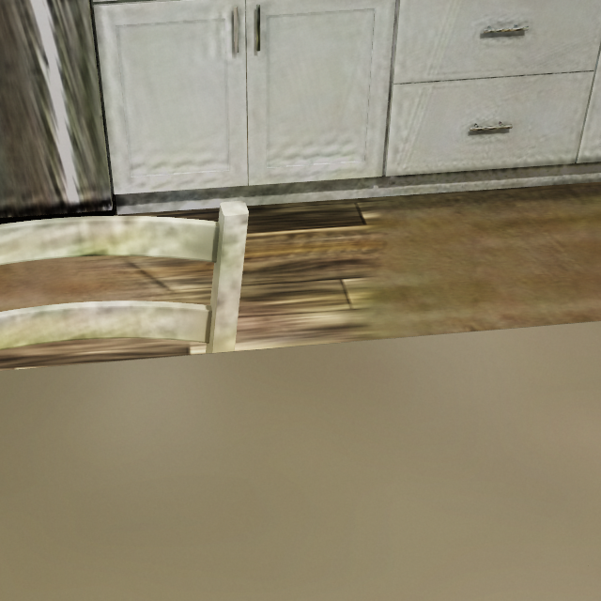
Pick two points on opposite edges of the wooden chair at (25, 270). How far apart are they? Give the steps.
True span: about 14.2 cm
Edges: (21, 221), (33, 344)
Span in the image = sqrt((33 - 21)^2 + (344 - 221)^2) = 124 px
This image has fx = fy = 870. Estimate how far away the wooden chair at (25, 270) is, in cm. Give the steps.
Distance = focal length * true span / span in the image = 870 * 14.2 / 124 = 99.6 cm
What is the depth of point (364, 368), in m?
0.735
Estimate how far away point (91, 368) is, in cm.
75.5
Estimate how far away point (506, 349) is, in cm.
74.7
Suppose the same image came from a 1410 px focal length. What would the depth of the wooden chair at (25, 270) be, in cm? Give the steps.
Distance = focal length * true span / span in the image = 1410 * 14.2 / 124 = 161.5 cm
